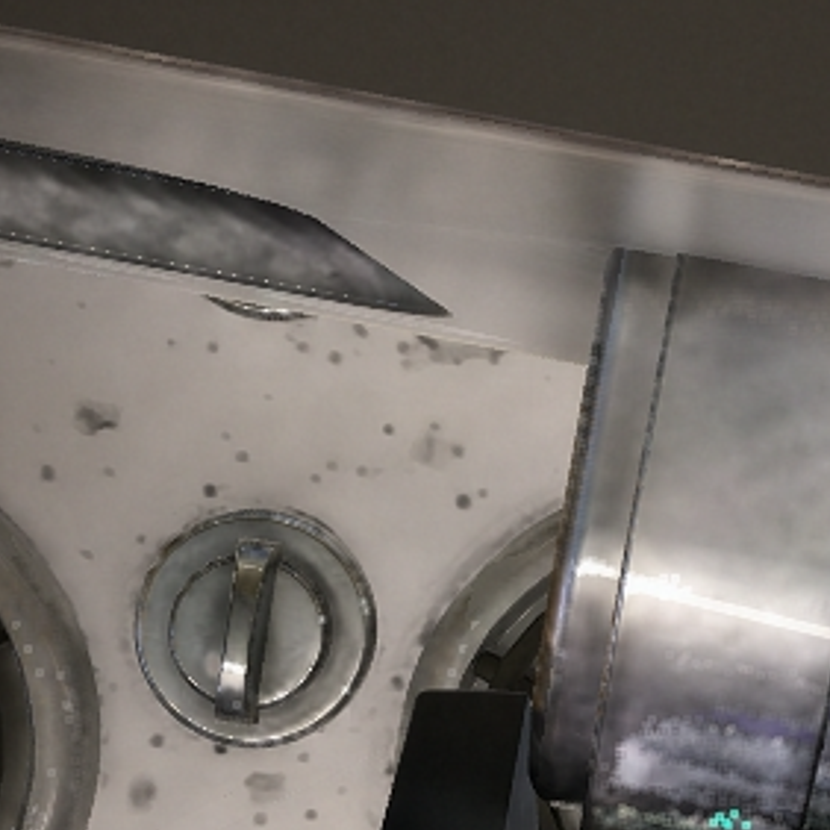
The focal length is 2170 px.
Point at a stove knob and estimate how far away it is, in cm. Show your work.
Location: (254, 654)
Opposite edges: (185, 679), (314, 583)
Size in pixels = sqrt((314 - 185)**2 + (679 - 583)**2) = 161 px
Actual size ~ 3.5 cm
Distance from the camera = focal length * actual size / size in pixels = 2170 * 3.5 / 161 = 47.2 cm
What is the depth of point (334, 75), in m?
0.075
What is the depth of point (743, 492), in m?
0.107
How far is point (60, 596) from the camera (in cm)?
48.3
